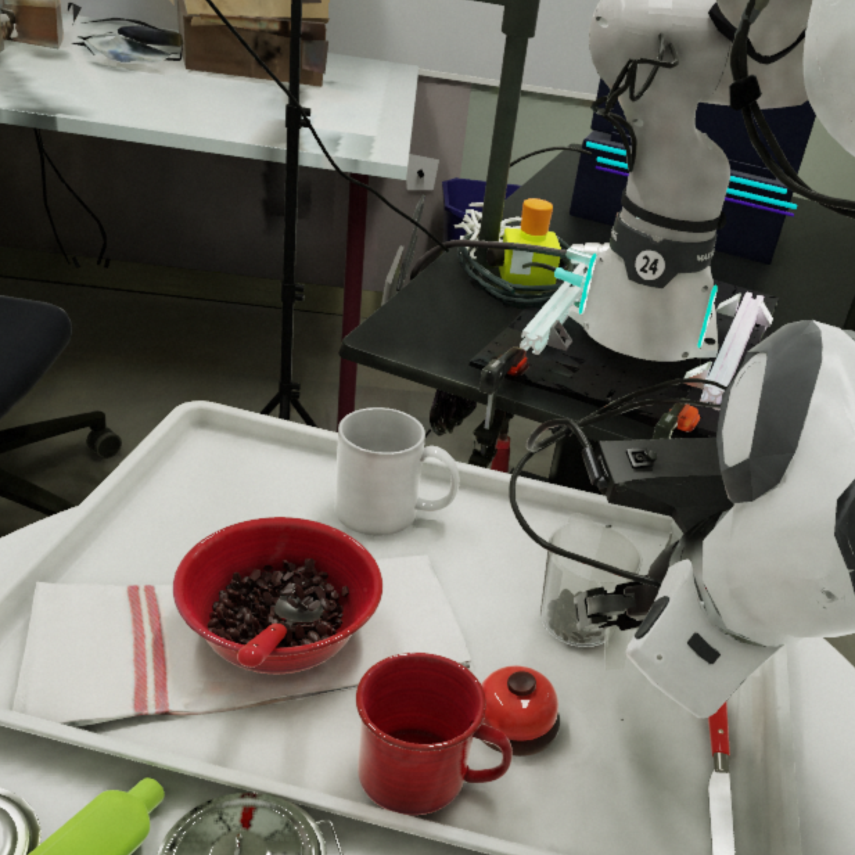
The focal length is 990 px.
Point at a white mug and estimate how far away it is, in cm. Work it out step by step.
Position in the image: (398, 438)
Endpoints: (336, 469), (458, 475)
Size in the image = √((458 - 336)² + (475 - 469)²) = 122 px
Actual size ≈ 11.5 cm
Distance = focal length · actual size / size in the image = 990 · 11.5 / 122 = 93.3 cm
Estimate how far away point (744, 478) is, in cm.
54.7
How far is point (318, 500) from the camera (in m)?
0.992
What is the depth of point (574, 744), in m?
0.783
